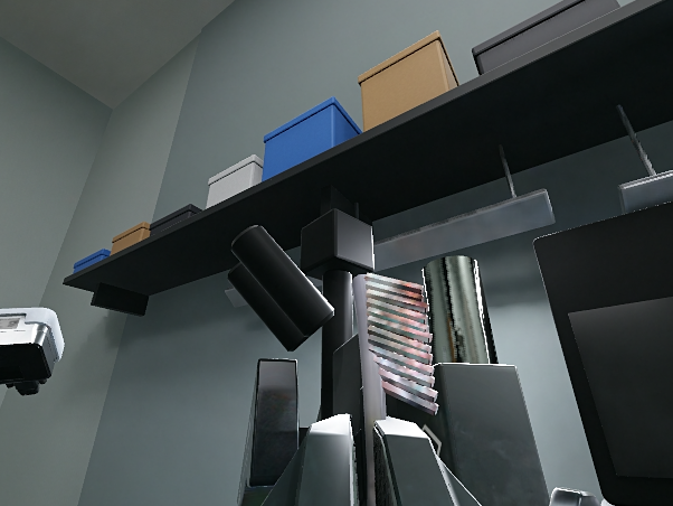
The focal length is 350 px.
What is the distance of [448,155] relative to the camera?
50.3 centimetres

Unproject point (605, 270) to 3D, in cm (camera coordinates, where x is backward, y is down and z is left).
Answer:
(-35.3, 1.8, -27.9)

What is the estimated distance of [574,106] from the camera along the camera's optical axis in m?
0.427

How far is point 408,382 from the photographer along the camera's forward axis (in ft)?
0.238

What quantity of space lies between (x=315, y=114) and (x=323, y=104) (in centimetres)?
2.2

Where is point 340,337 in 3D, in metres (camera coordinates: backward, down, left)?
(-0.309, 0.076, -0.004)

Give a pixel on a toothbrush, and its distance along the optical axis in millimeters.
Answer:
(394, 352), 78 millimeters

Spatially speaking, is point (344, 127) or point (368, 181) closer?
point (368, 181)

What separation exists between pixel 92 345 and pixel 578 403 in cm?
132.8

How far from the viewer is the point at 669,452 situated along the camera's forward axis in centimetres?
26.6

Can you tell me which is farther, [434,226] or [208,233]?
[208,233]

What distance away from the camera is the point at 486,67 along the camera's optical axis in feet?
1.463

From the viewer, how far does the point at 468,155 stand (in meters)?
0.504

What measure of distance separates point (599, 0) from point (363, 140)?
306 millimetres

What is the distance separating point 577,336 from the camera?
0.340 m

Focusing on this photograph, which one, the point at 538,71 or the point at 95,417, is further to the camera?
the point at 95,417

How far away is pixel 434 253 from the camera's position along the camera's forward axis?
1.613 ft

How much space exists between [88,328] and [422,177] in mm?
1246
